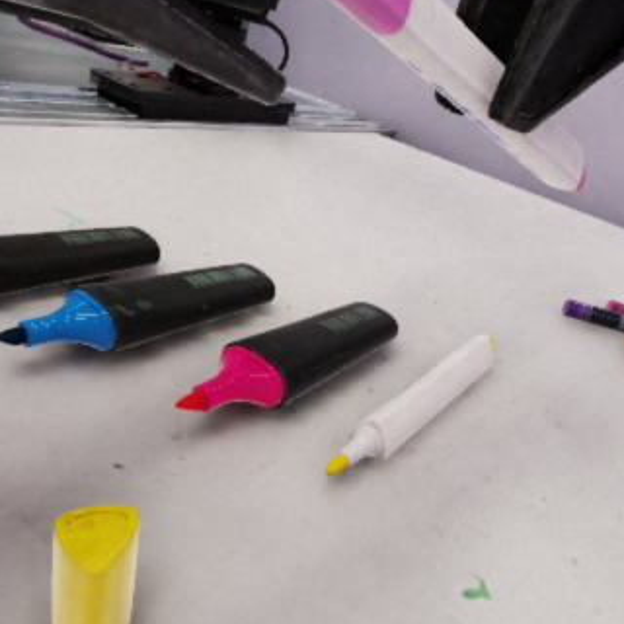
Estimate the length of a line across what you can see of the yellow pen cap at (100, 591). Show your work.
Actual size: about 1.3 cm
Opposite edges: (53, 588), (132, 594)
Apparent size = sqrt((132 - 53)^2 + (594 - 588)^2) = 79 px
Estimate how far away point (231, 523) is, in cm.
12.9
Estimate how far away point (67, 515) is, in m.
0.086
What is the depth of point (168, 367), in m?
0.174
